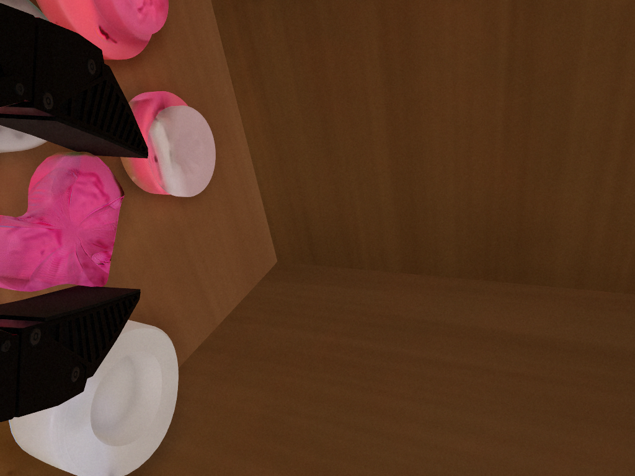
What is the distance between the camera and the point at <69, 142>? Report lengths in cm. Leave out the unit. 17
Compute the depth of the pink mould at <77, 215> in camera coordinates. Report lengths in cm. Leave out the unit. 19
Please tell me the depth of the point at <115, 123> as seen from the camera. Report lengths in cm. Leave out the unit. 16
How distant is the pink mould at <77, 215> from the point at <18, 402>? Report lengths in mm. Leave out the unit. 87
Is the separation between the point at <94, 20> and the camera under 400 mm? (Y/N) Y
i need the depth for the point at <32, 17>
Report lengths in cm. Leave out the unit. 12
